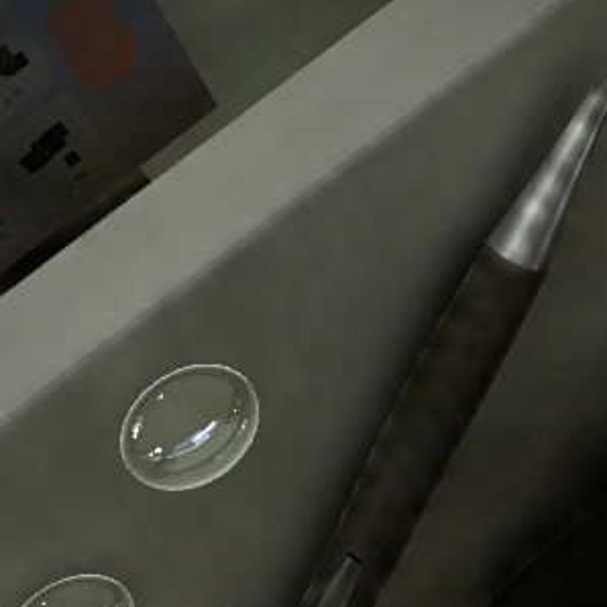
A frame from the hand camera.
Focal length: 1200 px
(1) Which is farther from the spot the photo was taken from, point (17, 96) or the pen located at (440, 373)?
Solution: point (17, 96)
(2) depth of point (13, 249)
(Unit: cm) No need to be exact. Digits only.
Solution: 40
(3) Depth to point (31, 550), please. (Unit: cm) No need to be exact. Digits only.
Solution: 16
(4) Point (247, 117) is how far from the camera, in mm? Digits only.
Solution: 161
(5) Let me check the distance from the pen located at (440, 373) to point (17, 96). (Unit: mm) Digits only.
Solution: 242
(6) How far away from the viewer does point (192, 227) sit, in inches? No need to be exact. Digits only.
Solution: 6
